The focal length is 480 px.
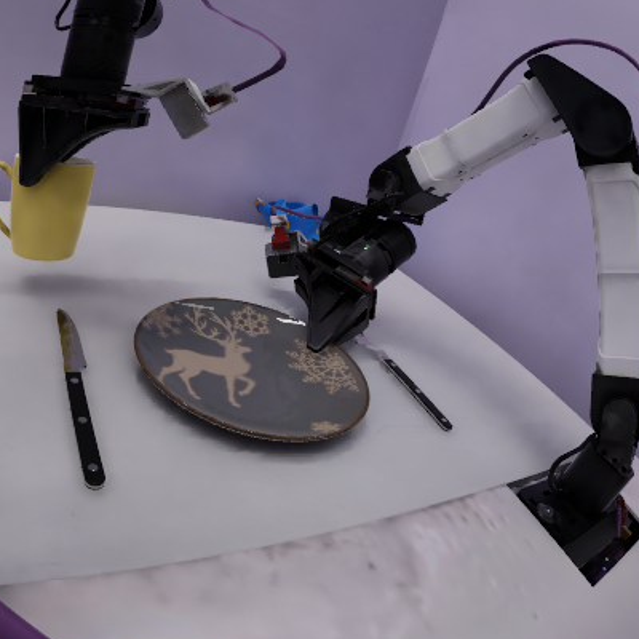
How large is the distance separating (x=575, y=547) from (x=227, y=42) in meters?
0.95

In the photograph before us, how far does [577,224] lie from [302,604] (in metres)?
0.80

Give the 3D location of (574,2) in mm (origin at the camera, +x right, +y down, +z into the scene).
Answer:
(528, -650, 726)

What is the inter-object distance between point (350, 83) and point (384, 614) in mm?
1024

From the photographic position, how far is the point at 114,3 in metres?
0.30

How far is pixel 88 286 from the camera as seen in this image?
473 mm

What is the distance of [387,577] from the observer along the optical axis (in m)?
0.26

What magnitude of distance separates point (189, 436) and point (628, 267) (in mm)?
410

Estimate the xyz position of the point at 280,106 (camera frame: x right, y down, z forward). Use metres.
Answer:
(-0.067, -0.450, 0.934)

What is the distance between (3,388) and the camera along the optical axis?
0.29m

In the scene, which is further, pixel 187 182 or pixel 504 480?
pixel 187 182

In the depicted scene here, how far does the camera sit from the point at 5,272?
44.3cm

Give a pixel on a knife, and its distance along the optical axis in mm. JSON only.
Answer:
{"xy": [87, 448], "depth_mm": 263}

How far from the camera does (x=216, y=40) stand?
0.80 metres

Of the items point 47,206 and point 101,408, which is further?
point 47,206

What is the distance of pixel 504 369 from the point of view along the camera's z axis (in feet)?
2.31

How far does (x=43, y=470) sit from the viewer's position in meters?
0.24

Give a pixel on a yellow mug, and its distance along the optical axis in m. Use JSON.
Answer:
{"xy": [37, 219], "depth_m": 0.378}

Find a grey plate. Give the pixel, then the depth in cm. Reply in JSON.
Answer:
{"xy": [190, 361], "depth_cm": 39.5}
